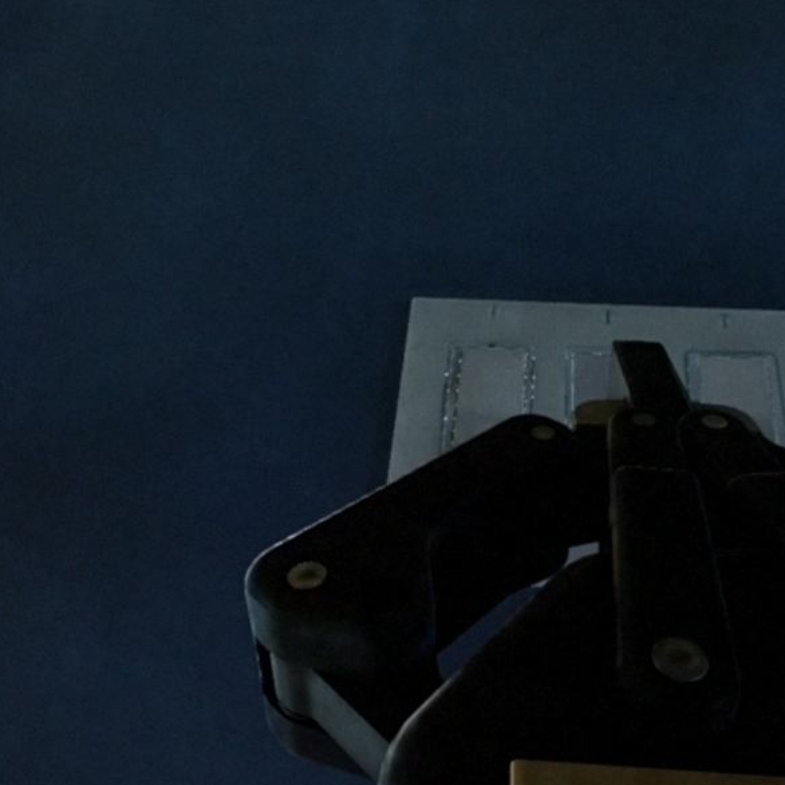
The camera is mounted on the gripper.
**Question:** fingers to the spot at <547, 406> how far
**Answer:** 3.7 inches

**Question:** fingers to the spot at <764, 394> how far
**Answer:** 4.5 inches

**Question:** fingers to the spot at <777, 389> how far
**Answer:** 4.7 inches

